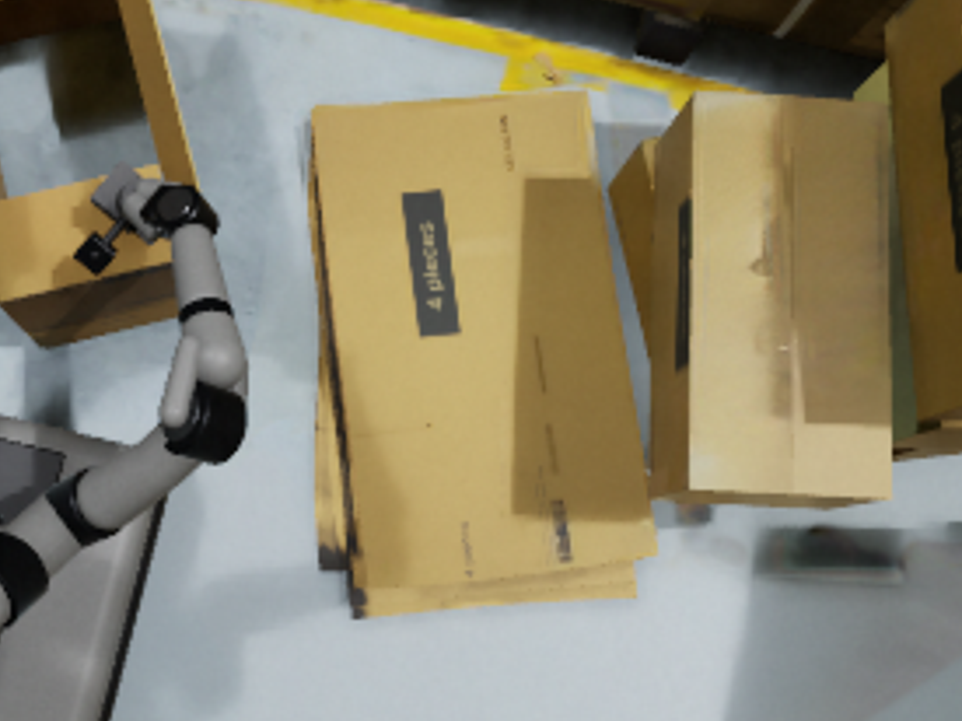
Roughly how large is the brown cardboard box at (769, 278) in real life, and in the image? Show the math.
True size ≈ 56.3 cm
Opposite edges: (769, 95), (769, 507)
Size in the image = 507 − 95 = 412 px
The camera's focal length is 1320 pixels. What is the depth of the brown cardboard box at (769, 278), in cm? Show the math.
Depth = focal length × true size ÷ size in the image = 1320 × 56.3 ÷ 412 = 180.4 cm
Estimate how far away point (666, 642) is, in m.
2.159
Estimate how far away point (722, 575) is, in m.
2.182
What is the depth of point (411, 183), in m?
2.204
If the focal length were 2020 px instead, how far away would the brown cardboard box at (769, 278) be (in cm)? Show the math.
Depth = focal length × true size ÷ size in the image = 2020 × 56.3 ÷ 412 = 276.0 cm
